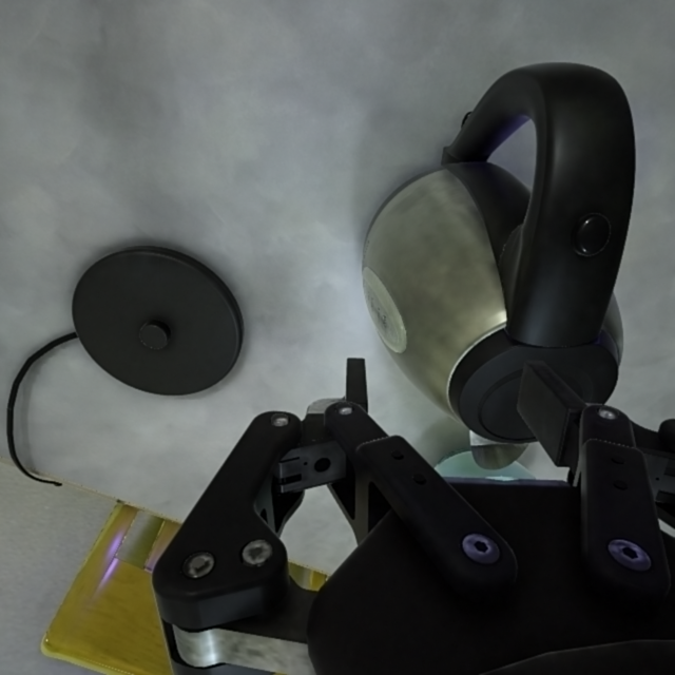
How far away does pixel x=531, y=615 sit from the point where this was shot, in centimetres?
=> about 6.8 cm
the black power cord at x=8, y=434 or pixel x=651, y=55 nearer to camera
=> pixel x=651, y=55
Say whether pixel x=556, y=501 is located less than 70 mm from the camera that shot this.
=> no
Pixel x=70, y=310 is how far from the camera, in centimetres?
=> about 41.3 cm
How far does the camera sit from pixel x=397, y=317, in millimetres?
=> about 257 mm
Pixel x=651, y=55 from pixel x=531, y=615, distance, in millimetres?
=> about 406 mm
